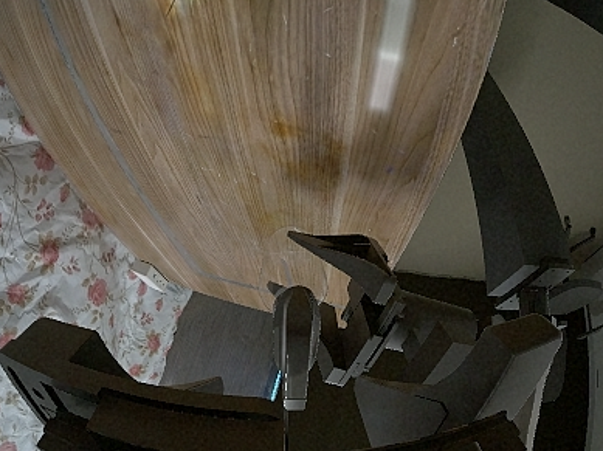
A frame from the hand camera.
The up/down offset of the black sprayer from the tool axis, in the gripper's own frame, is 2.4 cm up.
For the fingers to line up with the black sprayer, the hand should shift 0.9 cm right.
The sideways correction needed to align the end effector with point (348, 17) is 4.7 cm right.
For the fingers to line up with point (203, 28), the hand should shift 7.5 cm left.
